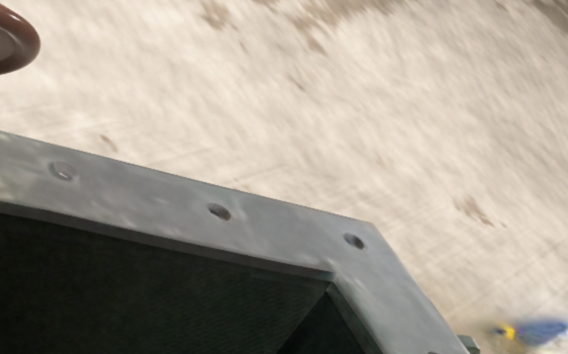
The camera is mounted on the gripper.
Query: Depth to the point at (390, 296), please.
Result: Roughly 495 millimeters.
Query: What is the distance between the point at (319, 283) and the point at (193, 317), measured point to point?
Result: It comes to 50 millimeters.
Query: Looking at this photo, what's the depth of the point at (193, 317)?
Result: Around 476 millimeters.
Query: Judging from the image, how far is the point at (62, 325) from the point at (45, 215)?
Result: Roughly 54 millimeters.
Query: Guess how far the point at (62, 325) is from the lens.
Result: The depth is 453 millimeters.
